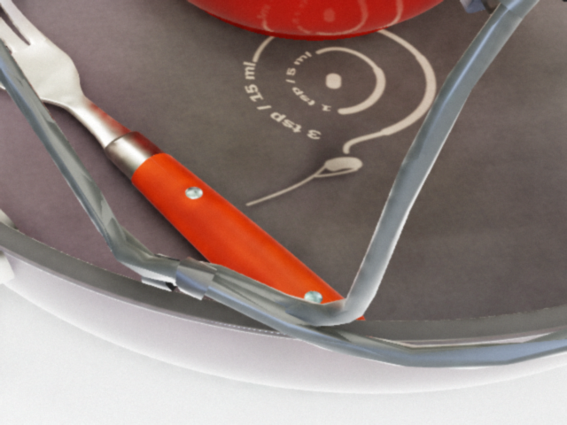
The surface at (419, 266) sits 0.48 m from the camera.
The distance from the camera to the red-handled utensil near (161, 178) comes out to 0.48 m.
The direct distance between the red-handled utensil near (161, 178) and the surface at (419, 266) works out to 0.08 m.
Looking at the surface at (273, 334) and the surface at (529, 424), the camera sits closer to the surface at (273, 334).
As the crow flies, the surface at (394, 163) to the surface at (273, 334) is 0.14 m.
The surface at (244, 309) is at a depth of 0.37 m.
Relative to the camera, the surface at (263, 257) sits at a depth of 0.46 m.
